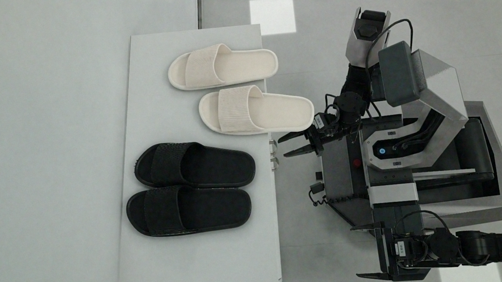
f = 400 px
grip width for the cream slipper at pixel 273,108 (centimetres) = 10
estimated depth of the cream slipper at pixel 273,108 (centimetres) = 88
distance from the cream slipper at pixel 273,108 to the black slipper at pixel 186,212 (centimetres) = 29
